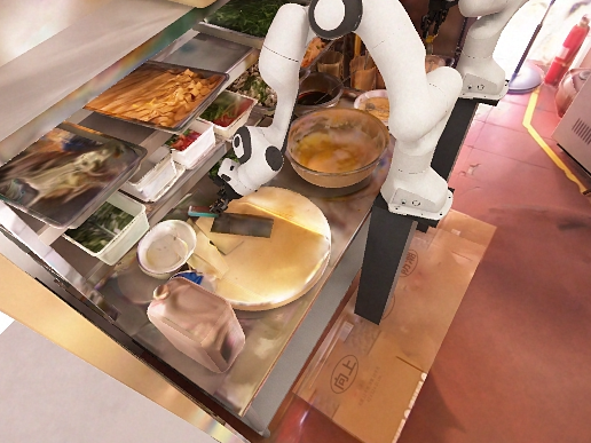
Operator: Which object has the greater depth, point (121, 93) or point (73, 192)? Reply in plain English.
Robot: It's point (121, 93).
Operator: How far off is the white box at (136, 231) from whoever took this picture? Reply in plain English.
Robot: I'd estimate 102.3 centimetres.
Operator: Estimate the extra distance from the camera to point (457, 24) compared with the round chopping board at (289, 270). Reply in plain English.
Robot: Close to 61.0 centimetres.
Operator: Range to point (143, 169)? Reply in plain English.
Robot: It's roughly 123.6 centimetres from the lens.
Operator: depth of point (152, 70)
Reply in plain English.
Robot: Depth: 114.4 centimetres.
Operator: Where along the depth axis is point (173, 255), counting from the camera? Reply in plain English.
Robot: 119.5 centimetres or so.
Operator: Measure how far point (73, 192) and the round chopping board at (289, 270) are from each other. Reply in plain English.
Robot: approx 64.2 centimetres
